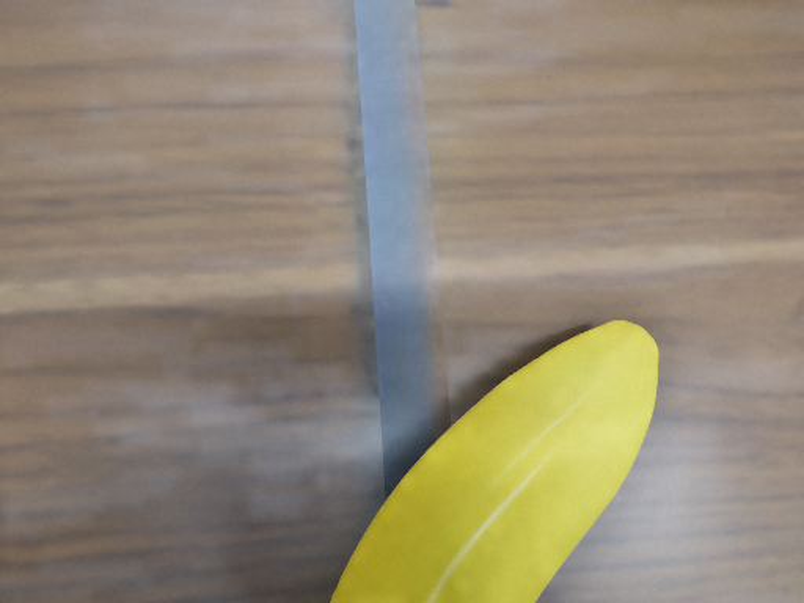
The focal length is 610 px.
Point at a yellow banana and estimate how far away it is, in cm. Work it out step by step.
Pixel: (460, 537)
Opposite edges: (444, 433), (582, 536)
Size in the image = √((582 − 444)² + (536 − 433)²) = 172 px
Physical size ≈ 3.5 cm
Distance = focal length × physical size ÷ size in the image = 610 × 3.5 ÷ 172 = 12.4 cm
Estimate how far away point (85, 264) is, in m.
0.161
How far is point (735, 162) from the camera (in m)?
0.174
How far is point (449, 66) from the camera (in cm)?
17.7
